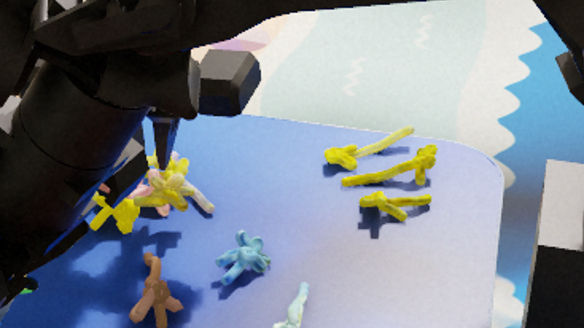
From the viewpoint of this photo, the point at column 209, row 198 is 1.5 m away.
A string stretched from the point at column 32, row 0 to the point at column 161, row 215 would measure 0.6 m.
The yellow pipe cleaner flower at column 126, row 207 is at a depth of 1.4 m.
Of the point at column 575, row 152 and the point at column 32, row 0, the one nearer the lens is the point at column 32, row 0.
